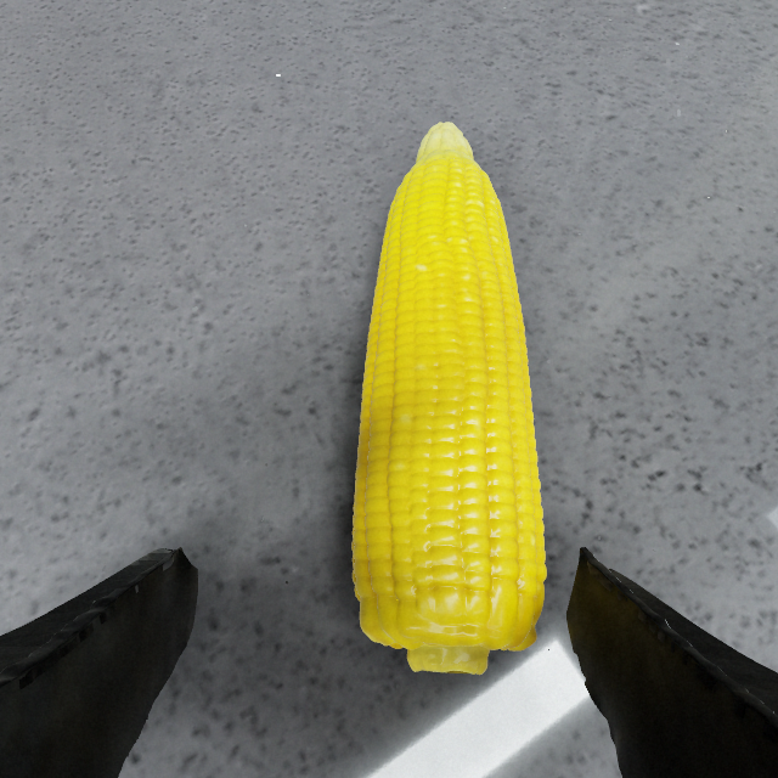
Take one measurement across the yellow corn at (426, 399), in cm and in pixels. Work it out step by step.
True size ≈ 4.3 cm
Endpoints: (362, 402), (530, 395)
Apparent size = √((530 − 362)² + (402 − 395)²) = 168 px
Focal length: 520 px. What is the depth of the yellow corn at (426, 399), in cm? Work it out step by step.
Distance from the camera = focal length × true size ÷ apparent size = 520 × 4.3 ÷ 168 = 13.3 cm
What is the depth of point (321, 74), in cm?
22.4
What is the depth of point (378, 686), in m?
0.138
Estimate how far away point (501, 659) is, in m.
0.141
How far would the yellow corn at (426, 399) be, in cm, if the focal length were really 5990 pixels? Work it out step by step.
Distance from the camera = focal length × true size ÷ apparent size = 5990 × 4.3 ÷ 168 = 153.3 cm
